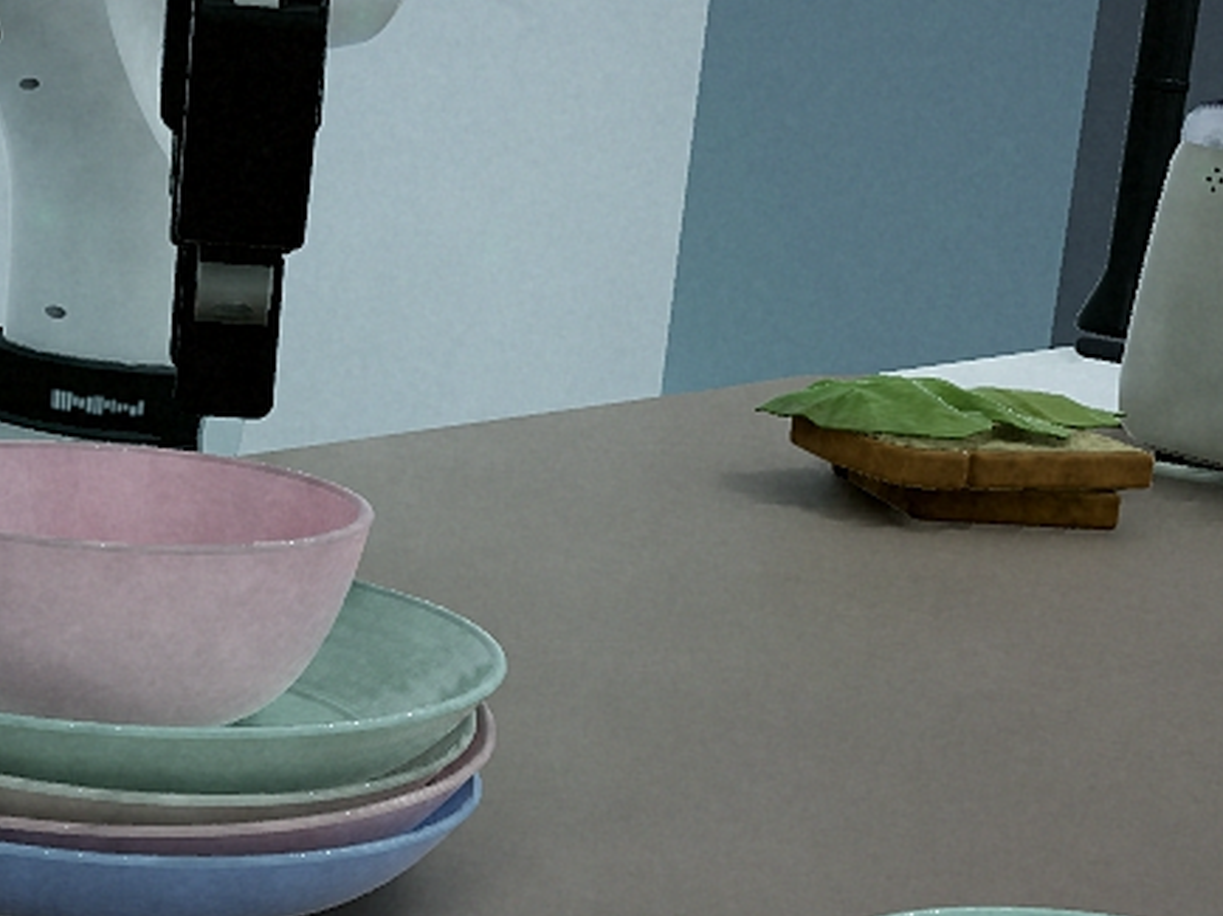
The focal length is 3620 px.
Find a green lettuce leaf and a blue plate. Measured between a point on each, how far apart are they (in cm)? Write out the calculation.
Green lettuce leaf: at (852, 407), depth ≈ 155.7 cm
Blue plate: at (63, 900), depth ≈ 84.9 cm
Offset in the image plane ≈ 27.7 cm
Depth offset = 155.7 - 84.9 = 70.8 cm
Straight-line distance = √(offset in the image plane² + depth offset²) = √(27.7² + 70.8²) = 76.0 cm
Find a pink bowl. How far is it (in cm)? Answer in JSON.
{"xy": [57, 562], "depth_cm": 86.2}
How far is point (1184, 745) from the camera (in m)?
1.200
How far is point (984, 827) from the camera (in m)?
1.068
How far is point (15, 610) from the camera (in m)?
0.869
